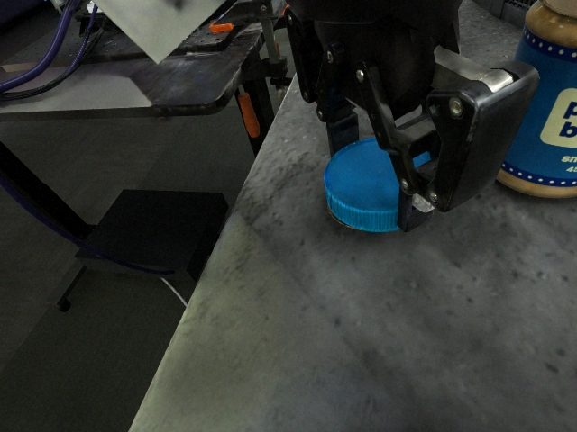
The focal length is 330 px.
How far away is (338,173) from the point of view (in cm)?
22.2

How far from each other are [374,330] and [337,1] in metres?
0.157

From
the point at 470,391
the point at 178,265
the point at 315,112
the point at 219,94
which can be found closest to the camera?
the point at 470,391

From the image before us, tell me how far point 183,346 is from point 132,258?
1.083 meters

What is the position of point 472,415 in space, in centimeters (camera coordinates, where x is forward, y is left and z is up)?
(15.0, -8.4, -9.1)

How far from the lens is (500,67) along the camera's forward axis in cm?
11.1

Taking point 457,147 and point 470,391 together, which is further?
point 470,391

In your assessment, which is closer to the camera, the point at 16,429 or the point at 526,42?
the point at 526,42

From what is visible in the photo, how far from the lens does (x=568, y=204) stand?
8.33 inches

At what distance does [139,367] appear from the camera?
120.2 centimetres

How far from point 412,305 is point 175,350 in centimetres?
14.2

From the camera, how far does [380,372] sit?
16.9 centimetres

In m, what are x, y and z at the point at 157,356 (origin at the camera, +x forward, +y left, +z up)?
(1.216, 0.485, -0.522)

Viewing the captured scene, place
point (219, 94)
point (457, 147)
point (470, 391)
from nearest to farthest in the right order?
point (457, 147)
point (470, 391)
point (219, 94)

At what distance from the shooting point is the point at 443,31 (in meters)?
0.120

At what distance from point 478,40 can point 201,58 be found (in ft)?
1.180

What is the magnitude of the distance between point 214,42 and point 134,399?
117.6 cm

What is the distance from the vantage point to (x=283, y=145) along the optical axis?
12.21 inches

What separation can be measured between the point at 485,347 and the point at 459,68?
0.444ft

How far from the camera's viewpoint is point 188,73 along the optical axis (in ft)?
1.494

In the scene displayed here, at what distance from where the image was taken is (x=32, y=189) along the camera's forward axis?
1231 mm

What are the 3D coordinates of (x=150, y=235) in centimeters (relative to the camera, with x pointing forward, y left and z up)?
(122.0, 51.4, -7.2)

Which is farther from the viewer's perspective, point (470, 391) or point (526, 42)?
point (526, 42)
